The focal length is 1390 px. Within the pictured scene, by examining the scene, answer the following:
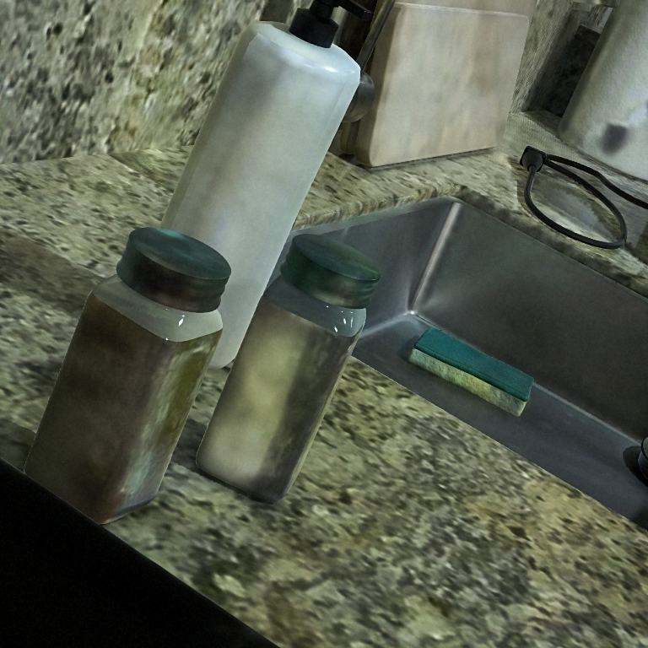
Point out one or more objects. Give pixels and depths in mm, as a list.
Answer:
- wooden board (460, 76): 1398 mm
- jar (289, 372): 621 mm
- sponge (506, 385): 1240 mm

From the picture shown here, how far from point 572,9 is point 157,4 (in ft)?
3.204

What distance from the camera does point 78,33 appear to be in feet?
3.005

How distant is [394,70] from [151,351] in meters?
0.755

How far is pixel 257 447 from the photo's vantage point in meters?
0.634

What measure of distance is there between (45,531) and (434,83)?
972mm

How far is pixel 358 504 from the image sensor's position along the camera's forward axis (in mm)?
678

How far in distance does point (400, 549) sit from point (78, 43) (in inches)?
17.50

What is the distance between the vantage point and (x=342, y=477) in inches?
27.44

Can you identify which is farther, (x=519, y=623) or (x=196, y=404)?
(x=196, y=404)

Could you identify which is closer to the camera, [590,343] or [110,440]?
[110,440]

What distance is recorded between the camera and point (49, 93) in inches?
36.30

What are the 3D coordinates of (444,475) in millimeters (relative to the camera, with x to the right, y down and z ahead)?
(65, 81, 745)

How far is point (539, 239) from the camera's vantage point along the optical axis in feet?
4.359

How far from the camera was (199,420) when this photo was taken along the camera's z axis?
2.274ft

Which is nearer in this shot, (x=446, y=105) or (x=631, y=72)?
(x=446, y=105)

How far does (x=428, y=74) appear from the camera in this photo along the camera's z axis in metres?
1.321

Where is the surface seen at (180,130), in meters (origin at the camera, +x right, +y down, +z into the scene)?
(-0.114, -0.153, 1.097)
